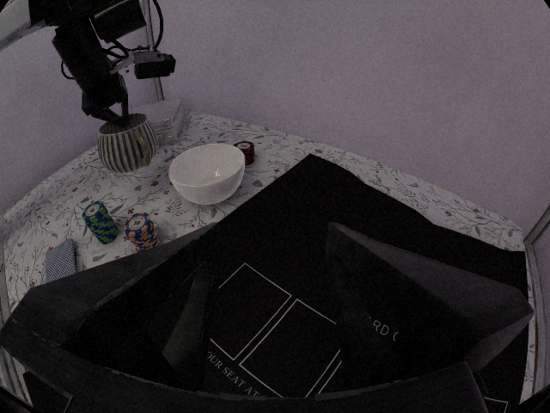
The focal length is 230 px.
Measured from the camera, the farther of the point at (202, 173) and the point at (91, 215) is the point at (202, 173).
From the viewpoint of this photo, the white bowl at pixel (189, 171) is 387 mm away.
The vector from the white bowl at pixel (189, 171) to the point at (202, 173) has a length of 25 mm.
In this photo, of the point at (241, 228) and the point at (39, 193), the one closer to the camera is the point at (241, 228).
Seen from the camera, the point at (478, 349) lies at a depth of 20 mm.
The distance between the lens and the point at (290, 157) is 463 mm.
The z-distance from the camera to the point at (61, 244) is 276 mm.
